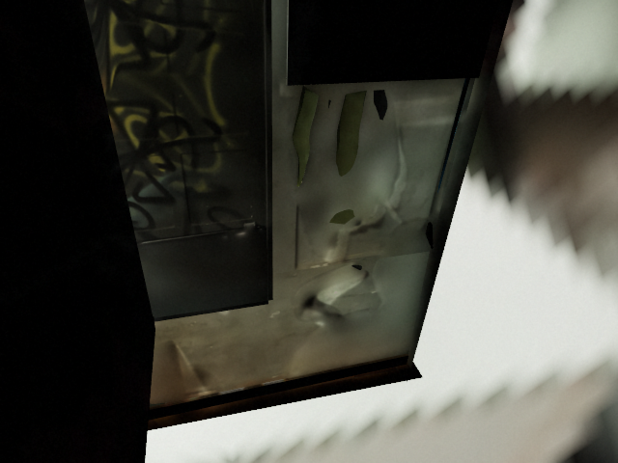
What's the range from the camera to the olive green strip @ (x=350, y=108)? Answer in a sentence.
Its depth is about 121.9 cm.
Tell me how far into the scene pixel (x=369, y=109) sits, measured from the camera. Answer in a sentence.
That's 125.5 cm.
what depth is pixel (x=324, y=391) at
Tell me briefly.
Estimated at 180.5 cm.
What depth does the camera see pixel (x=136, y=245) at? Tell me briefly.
About 109.1 cm.
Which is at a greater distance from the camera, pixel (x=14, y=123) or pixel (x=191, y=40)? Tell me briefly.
Probably pixel (x=191, y=40).
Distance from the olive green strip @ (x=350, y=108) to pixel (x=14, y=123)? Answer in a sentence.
They're about 93.2 cm apart.
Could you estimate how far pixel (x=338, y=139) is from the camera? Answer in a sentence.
The depth is 127.3 cm.
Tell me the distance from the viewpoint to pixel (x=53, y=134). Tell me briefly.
Looks like 55.5 cm.
